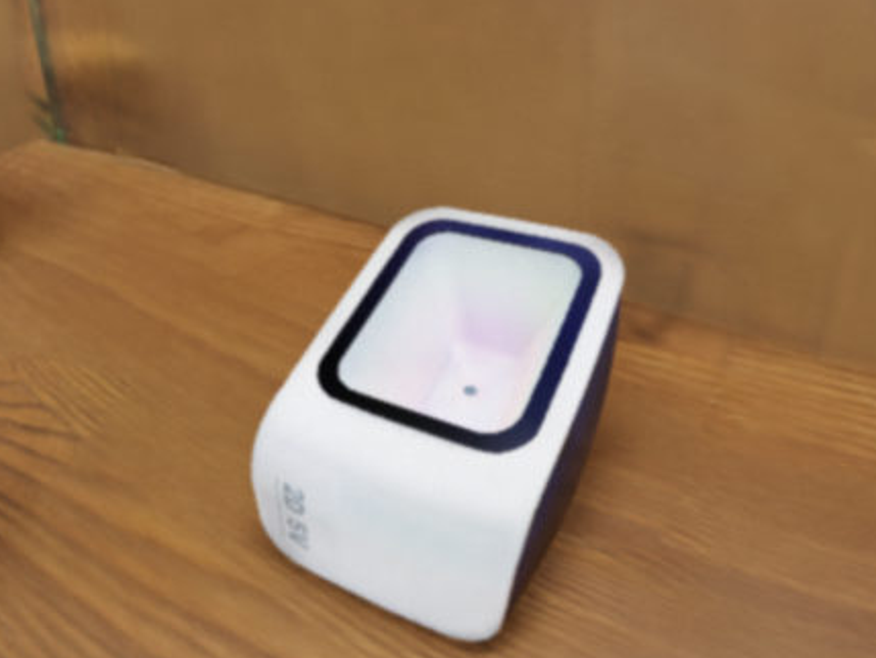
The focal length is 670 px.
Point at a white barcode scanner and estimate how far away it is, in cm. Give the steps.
Location: (497, 364)
Edges: (316, 335), (583, 468)
Apparent size = sqrt((583 - 316)**2 + (468 - 335)**2) = 298 px
Actual size ~ 9.6 cm
Distance from the camera = focal length * actual size / apparent size = 670 * 9.6 / 298 = 21.6 cm
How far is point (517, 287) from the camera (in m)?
0.229
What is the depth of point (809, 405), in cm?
25.4
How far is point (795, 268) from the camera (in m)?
0.281
